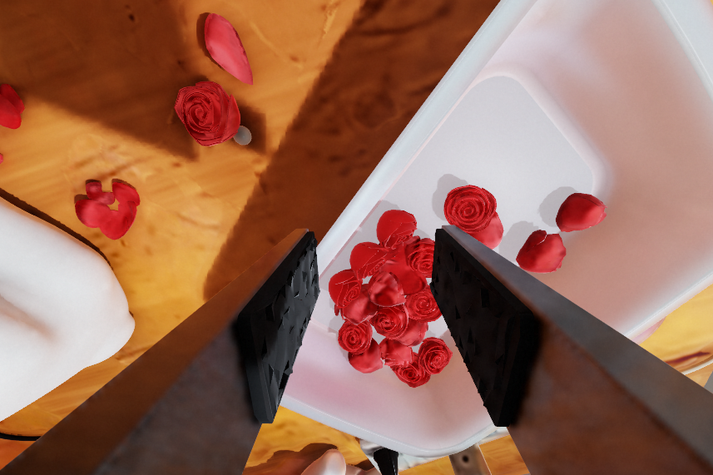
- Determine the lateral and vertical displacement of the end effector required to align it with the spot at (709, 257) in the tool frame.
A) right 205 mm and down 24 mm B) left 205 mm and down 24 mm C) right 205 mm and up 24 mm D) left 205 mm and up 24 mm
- A
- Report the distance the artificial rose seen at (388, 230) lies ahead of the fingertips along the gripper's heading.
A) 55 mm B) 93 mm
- B
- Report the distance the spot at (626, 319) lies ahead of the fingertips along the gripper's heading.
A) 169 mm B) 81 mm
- B
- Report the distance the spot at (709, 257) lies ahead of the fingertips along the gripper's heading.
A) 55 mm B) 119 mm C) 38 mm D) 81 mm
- D
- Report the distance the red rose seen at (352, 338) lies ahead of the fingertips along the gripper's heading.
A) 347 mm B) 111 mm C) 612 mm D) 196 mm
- B
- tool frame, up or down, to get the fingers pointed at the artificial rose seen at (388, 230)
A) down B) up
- A
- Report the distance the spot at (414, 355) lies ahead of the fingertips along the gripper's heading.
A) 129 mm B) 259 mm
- A
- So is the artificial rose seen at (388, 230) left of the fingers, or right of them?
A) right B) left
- A
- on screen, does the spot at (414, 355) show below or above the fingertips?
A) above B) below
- B
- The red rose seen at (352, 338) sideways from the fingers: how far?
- left 14 mm
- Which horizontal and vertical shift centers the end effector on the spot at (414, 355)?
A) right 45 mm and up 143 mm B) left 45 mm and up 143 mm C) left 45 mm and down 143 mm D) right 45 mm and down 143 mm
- D
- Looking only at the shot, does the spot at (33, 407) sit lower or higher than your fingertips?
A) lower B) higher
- A
